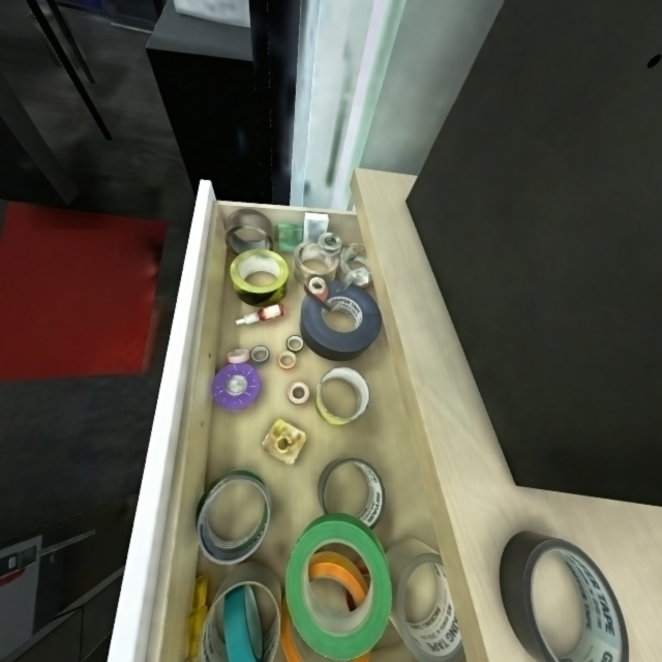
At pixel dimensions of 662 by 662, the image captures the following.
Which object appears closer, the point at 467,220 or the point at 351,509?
the point at 467,220

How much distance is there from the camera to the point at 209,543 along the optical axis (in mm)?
281

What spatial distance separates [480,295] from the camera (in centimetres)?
28.7

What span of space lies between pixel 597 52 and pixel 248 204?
47.6 cm

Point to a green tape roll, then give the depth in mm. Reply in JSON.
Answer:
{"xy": [347, 644], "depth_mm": 241}

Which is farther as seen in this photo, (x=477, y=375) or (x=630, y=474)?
(x=477, y=375)

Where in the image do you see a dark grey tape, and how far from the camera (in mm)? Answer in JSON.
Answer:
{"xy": [520, 557], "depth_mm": 208}

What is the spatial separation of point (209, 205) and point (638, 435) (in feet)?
1.980

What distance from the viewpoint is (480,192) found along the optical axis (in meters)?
0.282

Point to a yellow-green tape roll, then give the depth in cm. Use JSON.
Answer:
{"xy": [243, 292], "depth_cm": 43.9}

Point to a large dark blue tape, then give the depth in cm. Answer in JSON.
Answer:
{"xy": [358, 340], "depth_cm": 42.4}

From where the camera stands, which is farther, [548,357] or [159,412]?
[159,412]

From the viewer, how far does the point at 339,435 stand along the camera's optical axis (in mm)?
395

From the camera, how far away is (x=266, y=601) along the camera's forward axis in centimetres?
29.4

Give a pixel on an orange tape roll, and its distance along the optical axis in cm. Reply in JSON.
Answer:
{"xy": [332, 569], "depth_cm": 28.3}

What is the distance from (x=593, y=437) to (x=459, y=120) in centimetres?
38.1

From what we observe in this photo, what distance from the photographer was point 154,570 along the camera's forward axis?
22.4 cm

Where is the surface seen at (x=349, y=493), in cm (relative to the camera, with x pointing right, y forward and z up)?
(2.8, 36.1, -24.8)

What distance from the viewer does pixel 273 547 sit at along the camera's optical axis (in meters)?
0.318

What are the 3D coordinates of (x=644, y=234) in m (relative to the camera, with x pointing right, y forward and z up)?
(0.210, 0.158, 0.065)

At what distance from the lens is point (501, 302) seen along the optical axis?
0.855 ft

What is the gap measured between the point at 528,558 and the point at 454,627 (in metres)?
0.178
